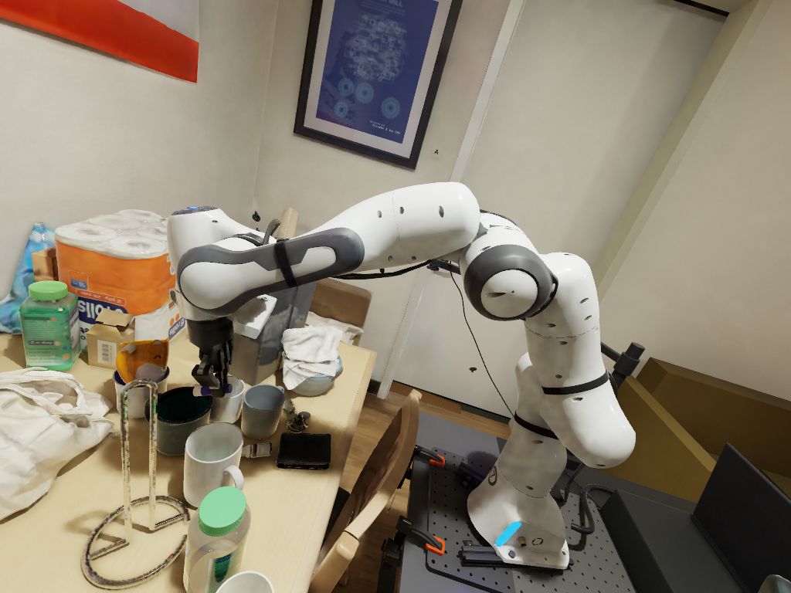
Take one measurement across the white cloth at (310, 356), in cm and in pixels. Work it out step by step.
Physical size ~ 15.1 cm
Edge pixels: (286, 358), (338, 355)
Apparent size = sqrt((338 - 286)**2 + (358 - 355)**2) = 52 px
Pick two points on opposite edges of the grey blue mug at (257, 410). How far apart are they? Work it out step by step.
Physical size ~ 8.1 cm
Edge pixels: (242, 409), (280, 413)
Apparent size = sqrt((280 - 242)**2 + (413 - 409)**2) = 38 px
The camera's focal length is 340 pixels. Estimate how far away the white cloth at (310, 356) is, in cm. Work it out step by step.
Depth = focal length * physical size / apparent size = 340 * 15.1 / 52 = 98.7 cm
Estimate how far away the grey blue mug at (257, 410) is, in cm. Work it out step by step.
Depth = focal length * physical size / apparent size = 340 * 8.1 / 38 = 72.5 cm
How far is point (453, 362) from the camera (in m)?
2.29
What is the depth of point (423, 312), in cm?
219.2
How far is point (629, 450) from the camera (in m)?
0.52
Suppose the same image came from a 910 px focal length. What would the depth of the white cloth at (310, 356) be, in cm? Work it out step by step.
Depth = focal length * physical size / apparent size = 910 * 15.1 / 52 = 264.2 cm
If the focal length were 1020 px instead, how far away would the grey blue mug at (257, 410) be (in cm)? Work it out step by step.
Depth = focal length * physical size / apparent size = 1020 * 8.1 / 38 = 217.4 cm
